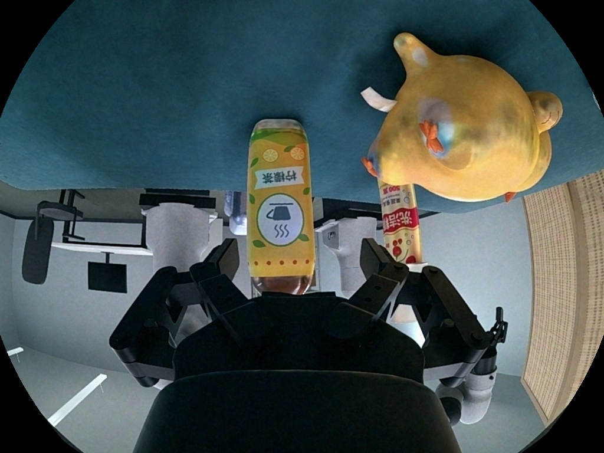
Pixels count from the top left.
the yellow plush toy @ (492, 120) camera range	0.073 meters.
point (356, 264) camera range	0.599 meters.
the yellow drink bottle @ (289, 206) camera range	0.186 meters.
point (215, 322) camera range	0.070 meters.
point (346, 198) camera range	0.493 meters.
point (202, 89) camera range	0.154 meters.
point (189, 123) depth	0.197 meters.
